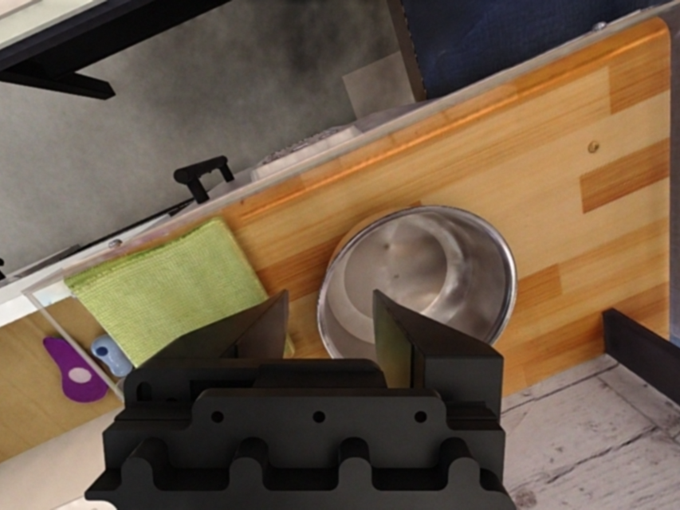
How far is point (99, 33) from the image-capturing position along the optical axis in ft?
1.429

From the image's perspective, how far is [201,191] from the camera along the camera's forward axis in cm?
32.7

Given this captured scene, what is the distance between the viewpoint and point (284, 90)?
647 millimetres

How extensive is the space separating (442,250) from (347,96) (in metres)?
0.552

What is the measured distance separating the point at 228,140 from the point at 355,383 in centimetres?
69.0

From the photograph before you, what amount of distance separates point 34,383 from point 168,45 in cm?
58.3

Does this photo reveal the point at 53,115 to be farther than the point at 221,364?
Yes

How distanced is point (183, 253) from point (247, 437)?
0.151 metres

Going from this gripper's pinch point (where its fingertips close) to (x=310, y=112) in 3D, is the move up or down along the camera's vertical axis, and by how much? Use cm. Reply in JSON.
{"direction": "up", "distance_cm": 31.6}

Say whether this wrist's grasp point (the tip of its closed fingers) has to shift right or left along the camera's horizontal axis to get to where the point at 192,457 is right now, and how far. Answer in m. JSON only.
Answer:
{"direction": "left", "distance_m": 0.025}

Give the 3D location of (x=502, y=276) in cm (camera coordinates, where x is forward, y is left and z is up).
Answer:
(19.2, -9.6, -1.3)

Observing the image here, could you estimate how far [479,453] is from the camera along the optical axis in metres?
0.065

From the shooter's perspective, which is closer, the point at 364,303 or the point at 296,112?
the point at 364,303

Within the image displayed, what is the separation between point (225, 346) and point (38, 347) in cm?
34.8

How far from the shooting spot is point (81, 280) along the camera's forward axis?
18.9cm

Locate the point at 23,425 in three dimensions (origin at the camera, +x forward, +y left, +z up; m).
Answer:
(0.338, 0.331, -0.180)

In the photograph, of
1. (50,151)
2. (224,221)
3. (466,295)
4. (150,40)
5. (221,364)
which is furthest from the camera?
(50,151)

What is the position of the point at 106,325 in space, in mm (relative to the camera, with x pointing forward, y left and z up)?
(201, 145, -44)

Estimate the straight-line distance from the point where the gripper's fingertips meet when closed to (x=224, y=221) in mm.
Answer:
84

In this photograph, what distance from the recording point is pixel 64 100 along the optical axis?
0.603 m

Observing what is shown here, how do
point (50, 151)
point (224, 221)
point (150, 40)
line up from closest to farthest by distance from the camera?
point (224, 221) → point (150, 40) → point (50, 151)

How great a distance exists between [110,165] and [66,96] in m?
0.134

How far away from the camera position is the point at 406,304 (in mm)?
234

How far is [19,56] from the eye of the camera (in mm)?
164

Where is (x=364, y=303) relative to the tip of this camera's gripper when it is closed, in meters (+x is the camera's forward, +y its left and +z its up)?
(0.070, -0.022, -0.011)

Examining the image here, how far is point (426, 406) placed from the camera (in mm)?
63

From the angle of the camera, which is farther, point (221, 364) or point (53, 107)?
point (53, 107)
